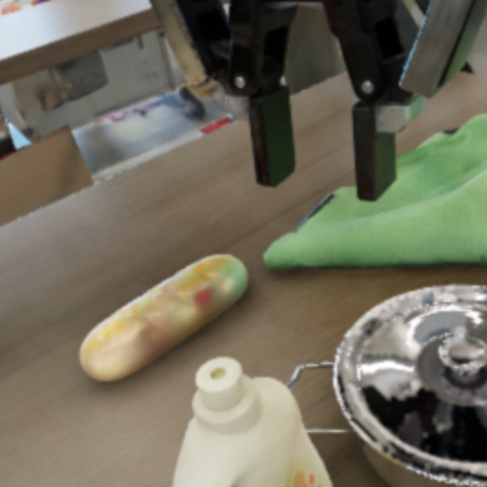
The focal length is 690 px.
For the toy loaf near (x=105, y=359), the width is 3.2 centimeters.
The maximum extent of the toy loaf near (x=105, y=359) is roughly 9.7 centimeters.
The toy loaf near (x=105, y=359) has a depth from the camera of 32.7 centimeters.
